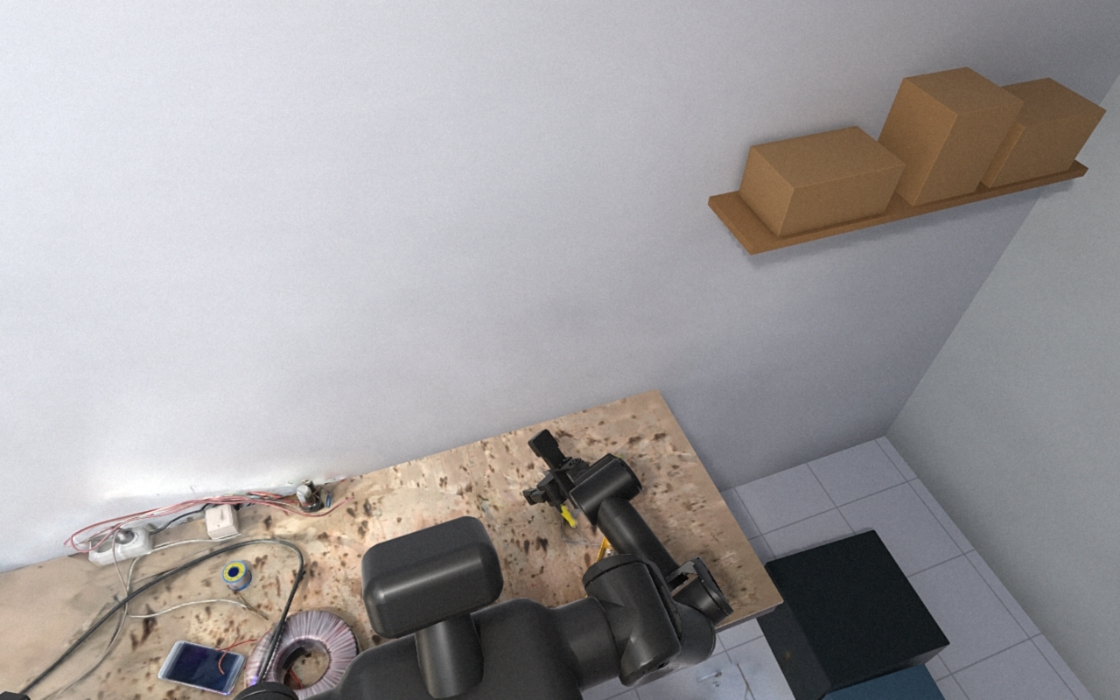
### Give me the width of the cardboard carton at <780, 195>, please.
0.18 m

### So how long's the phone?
0.15 m

